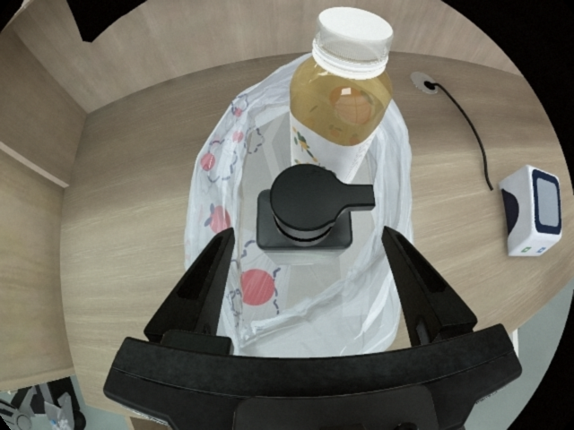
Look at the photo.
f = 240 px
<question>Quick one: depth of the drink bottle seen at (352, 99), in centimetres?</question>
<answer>around 11.4 cm</answer>
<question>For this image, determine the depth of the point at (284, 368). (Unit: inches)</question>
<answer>around 1.8 in</answer>
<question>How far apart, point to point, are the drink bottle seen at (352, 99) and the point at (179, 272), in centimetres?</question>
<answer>around 22.9 cm</answer>
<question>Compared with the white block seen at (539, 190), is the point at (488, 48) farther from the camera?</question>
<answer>yes</answer>
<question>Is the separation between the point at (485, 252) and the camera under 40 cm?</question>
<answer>yes</answer>
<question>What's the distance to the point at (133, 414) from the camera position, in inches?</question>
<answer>around 7.2 in</answer>
